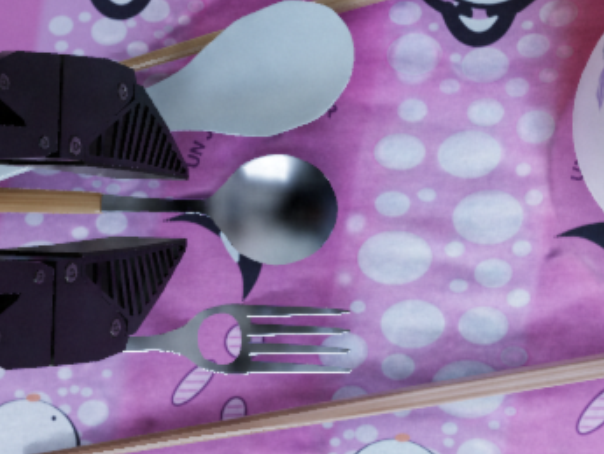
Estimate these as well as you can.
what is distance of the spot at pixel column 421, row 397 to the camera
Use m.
0.198
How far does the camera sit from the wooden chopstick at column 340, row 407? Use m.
0.204
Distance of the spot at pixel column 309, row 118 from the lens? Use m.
0.197
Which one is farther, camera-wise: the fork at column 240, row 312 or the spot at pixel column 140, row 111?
fork at column 240, row 312
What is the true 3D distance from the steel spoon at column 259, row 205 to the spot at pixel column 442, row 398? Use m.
0.095
